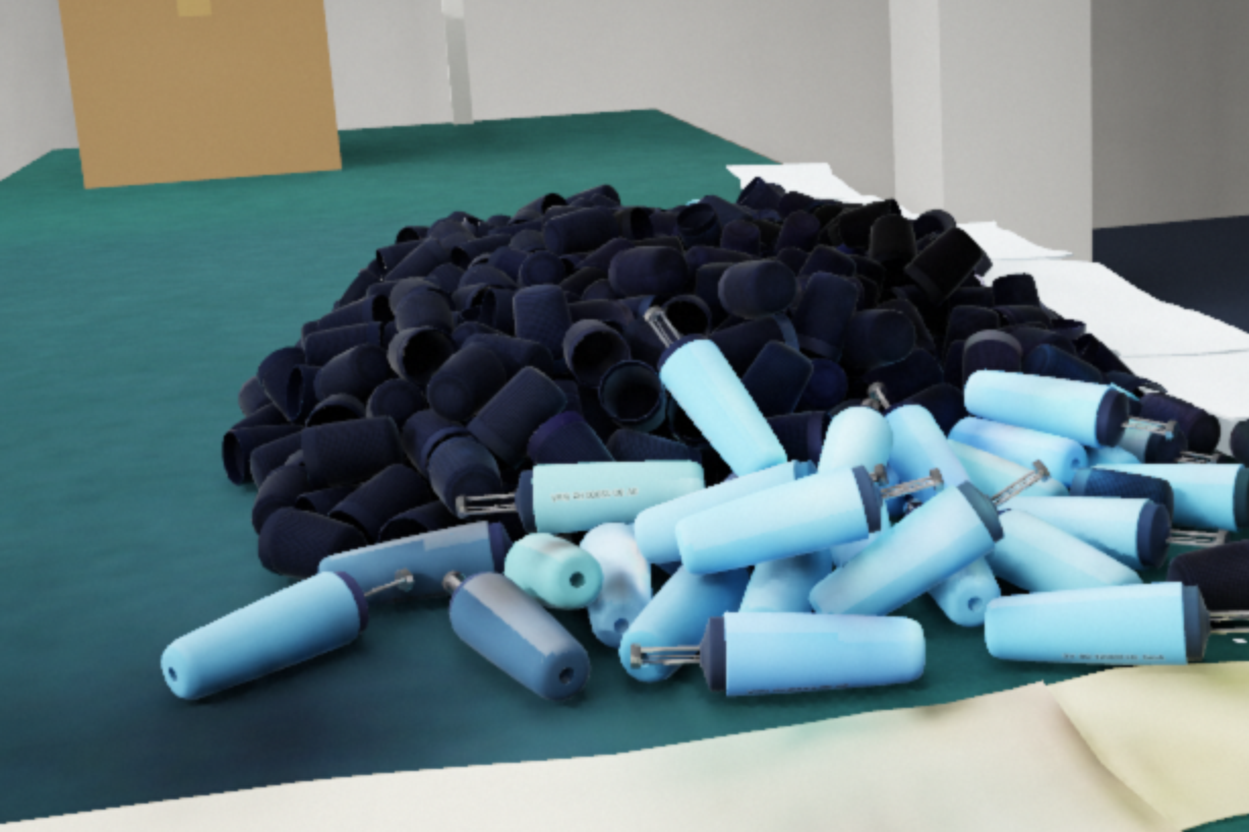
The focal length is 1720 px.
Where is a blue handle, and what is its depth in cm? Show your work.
Position in the image: (745, 670)
Edge pixels: (630, 654), (925, 654)
Size in the image = 925 − 630 = 295 px
True size ≈ 12.7 cm
Depth = focal length × true size ÷ size in the image = 1720 × 12.7 ÷ 295 = 74.0 cm
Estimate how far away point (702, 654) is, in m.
0.742
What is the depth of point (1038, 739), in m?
0.683
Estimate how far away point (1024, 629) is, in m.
0.755
